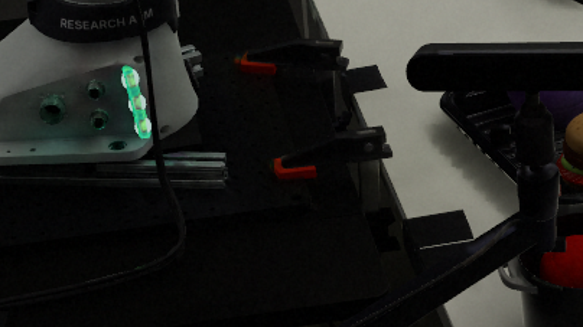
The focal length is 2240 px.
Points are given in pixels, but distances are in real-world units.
So how far is pixel 322,205 from pixel 183,320? No need to be exact. Tell me briefly.
Straight-line distance, pixel 322,205 to pixel 183,320: 0.2 m.
What is the direct line distance between pixel 476,187 and pixel 127,111? No need to be exact. Answer in a sentence.
Pixel 476,187 and pixel 127,111 are 0.3 m apart.
What depth would a depth sensor at the camera report for pixel 504,95? No need to be exact. Answer in a sentence.
Seen from the camera, pixel 504,95 lies at a depth of 2.2 m.
How far does the camera sit from pixel 127,111? No need to be exact. Answer in a sentence.
The depth of pixel 127,111 is 2.0 m.
Work out how far pixel 183,320 is from the camera's viewpoint. No need to be exact. Answer in a sentence.
Relative to the camera, pixel 183,320 sits at a depth of 1.9 m.
I'd like the distance from the camera to pixel 476,187. No need to be exact. Answer in a sentence.
Pixel 476,187 is at a depth of 2.1 m.
How far back from the lens is pixel 322,205? No need to be exact. Answer in a sentence.
The camera sees pixel 322,205 at a depth of 2.0 m.
